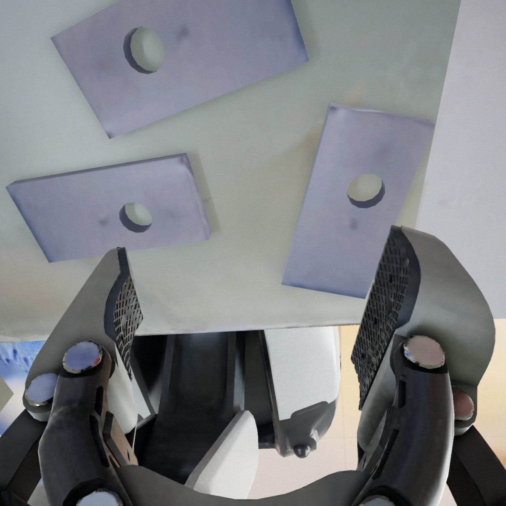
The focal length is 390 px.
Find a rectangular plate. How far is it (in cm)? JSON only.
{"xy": [349, 247], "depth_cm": 21.6}
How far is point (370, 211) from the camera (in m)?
0.20
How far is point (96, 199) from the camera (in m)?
0.21
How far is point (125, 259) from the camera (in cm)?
11.6
